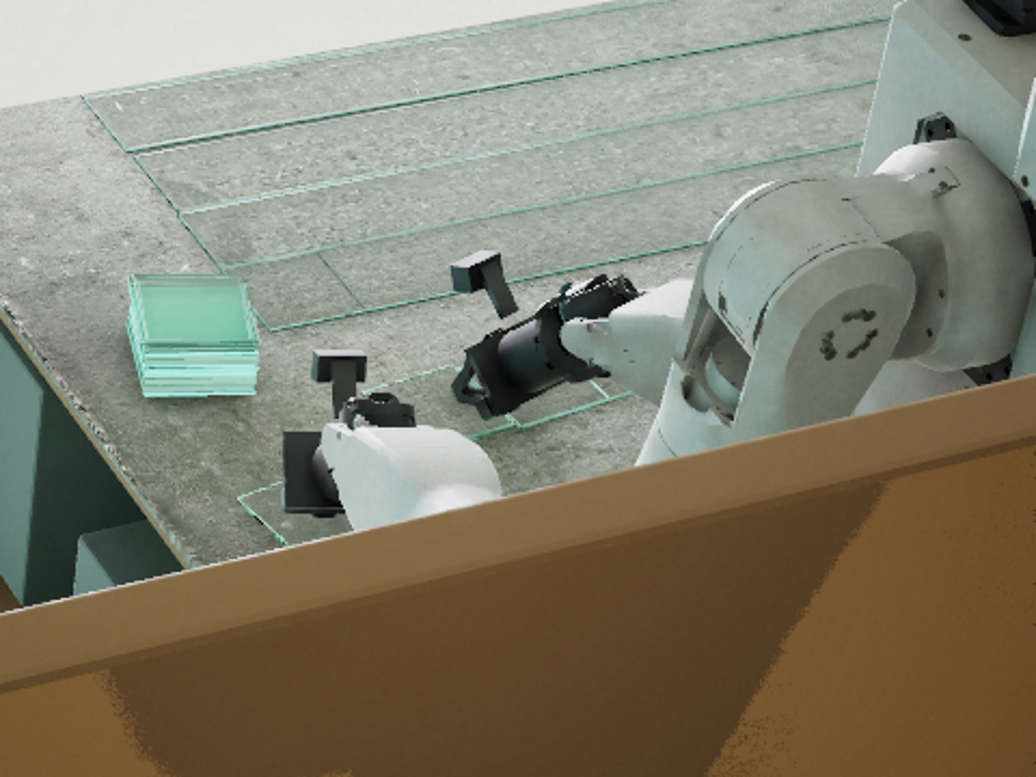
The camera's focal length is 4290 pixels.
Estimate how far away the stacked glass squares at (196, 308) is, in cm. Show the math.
Physical size: about 10.0 cm
Endpoints: (138, 308), (249, 308)
Apparent size = 249 - 138 = 111 px
Distance = focal length * physical size / apparent size = 4290 * 10.0 / 111 = 386.5 cm
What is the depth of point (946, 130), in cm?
290.5
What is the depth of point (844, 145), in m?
4.261
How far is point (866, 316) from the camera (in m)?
2.818
